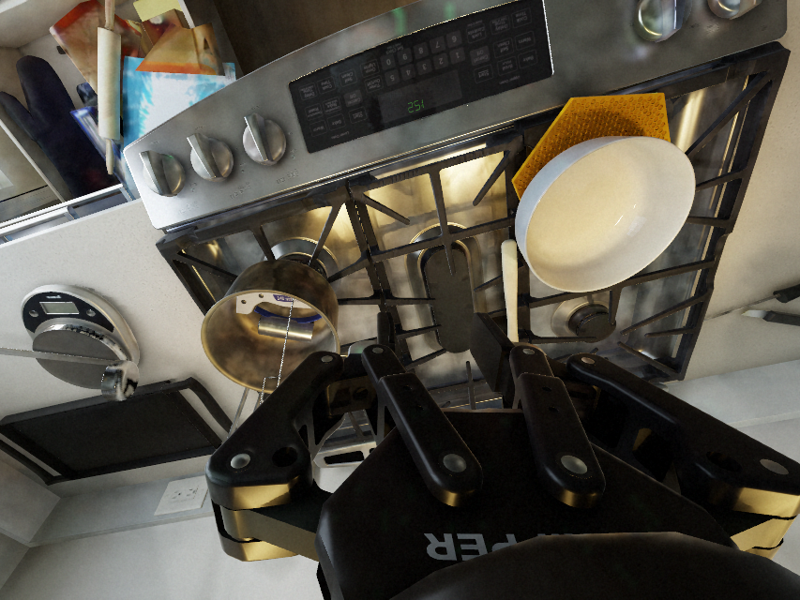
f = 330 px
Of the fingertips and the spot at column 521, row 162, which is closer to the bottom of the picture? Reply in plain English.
The fingertips are closer to the bottom edge than the spot at column 521, row 162.
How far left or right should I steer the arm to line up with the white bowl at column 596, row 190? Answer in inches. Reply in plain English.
The off-center distance of the white bowl from the gripper centerline is 9.8 inches right.
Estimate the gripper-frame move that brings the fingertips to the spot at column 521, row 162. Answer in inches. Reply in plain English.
The TCP reaches the spot at column 521, row 162 after a tool-frame translation of 6.5 inches right, 3.4 inches up and 12.4 inches forward.
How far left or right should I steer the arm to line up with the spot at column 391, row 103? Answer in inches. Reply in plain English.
The off-center distance of the spot at column 391, row 103 from the gripper centerline is 0.2 inches left.
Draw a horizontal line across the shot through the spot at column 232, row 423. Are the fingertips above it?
Yes.
